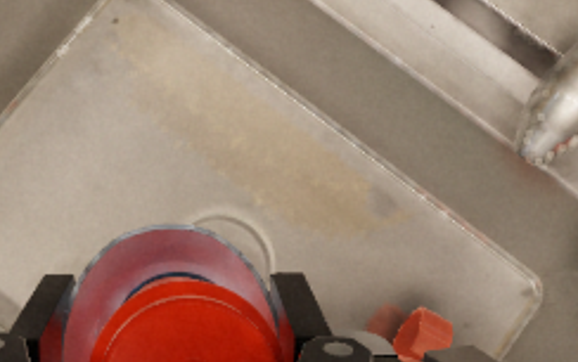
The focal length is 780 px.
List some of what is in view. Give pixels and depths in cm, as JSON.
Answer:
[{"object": "tap lever", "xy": [576, 95], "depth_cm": 21.3}, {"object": "red squeeze bottle", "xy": [183, 358], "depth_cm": 12.5}]

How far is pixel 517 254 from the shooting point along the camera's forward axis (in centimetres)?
30.4

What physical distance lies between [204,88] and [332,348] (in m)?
0.191

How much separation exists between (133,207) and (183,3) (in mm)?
82

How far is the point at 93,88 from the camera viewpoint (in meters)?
0.297

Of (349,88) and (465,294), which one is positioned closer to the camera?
(349,88)

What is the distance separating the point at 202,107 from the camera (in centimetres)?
30.2

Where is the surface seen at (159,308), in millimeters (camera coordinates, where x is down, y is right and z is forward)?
(21, -21, 126)

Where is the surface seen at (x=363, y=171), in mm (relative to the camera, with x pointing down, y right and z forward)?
(-4, 28, 307)

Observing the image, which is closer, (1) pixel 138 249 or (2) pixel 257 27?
(1) pixel 138 249

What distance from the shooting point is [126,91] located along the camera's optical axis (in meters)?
0.299

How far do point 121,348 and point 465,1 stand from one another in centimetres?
16.1

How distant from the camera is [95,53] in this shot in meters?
0.299

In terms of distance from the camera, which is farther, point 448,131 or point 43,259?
point 43,259

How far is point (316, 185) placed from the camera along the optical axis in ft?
0.997

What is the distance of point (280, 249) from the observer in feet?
0.979

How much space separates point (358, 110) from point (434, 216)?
5.5 cm

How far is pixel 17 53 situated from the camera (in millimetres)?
271
